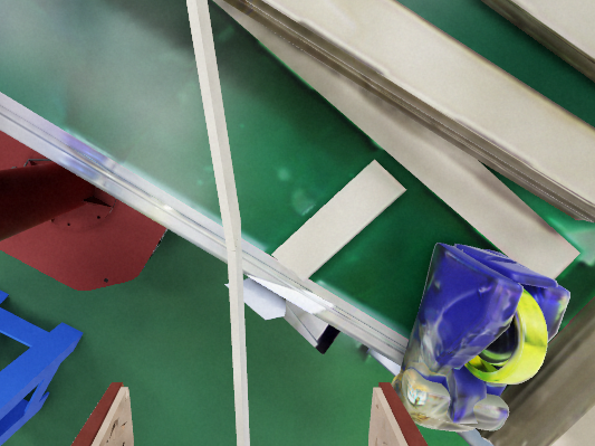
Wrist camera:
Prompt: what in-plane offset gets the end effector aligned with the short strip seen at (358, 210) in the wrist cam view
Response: right: 11.0 cm, up: 0.1 cm

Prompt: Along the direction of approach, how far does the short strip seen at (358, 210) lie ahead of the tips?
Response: 28.7 cm

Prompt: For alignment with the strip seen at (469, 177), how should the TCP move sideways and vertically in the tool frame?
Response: right: 22.2 cm, up: 3.6 cm

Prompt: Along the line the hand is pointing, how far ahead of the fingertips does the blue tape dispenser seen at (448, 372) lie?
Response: 23.1 cm

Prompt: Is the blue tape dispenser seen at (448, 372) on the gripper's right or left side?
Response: right

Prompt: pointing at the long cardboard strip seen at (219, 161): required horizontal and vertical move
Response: left: 1.1 cm, up: 7.7 cm

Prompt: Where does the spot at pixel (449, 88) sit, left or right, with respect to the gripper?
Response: right

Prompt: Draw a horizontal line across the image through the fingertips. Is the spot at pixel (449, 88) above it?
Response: yes

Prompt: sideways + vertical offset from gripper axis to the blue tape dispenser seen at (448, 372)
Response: right: 19.6 cm, down: 15.4 cm

